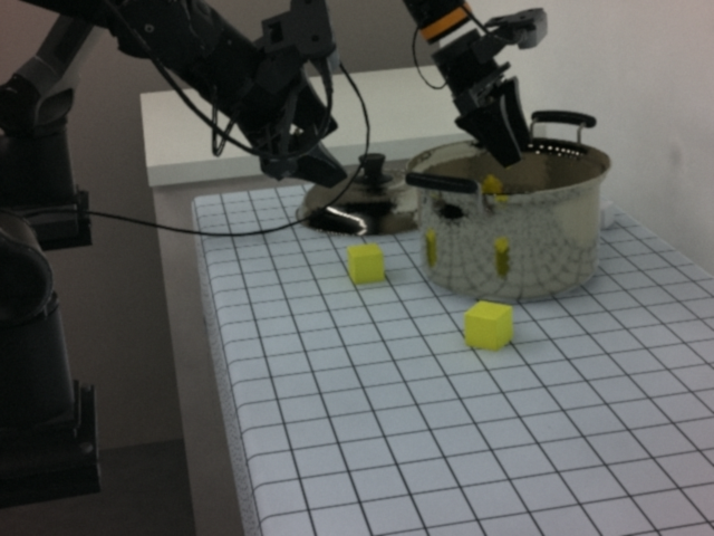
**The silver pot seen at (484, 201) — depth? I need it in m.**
1.16 metres

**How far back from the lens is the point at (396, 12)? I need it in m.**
2.29 metres

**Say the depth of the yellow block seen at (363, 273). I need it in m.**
1.28 metres

